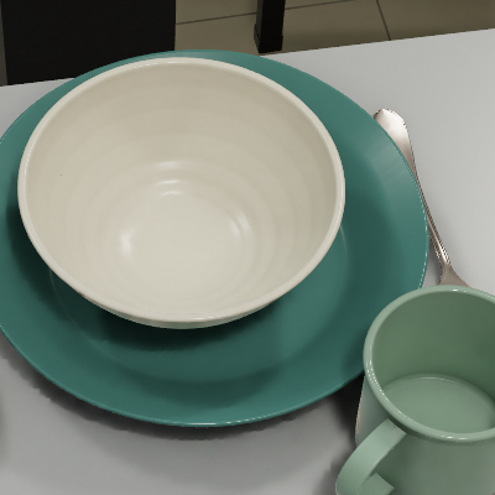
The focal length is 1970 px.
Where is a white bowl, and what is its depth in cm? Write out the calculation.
Position in the image: (178, 239)
Opposite edges: (78, 86), (284, 293)
Size in pixels = √((284 − 78)² + (293 − 86)²) = 292 px
True size ≈ 15.9 cm
Depth = focal length × true size / size in pixels = 1970 × 15.9 / 292 = 107.3 cm
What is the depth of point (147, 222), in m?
1.083
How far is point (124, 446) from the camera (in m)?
1.023
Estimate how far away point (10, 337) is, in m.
1.019
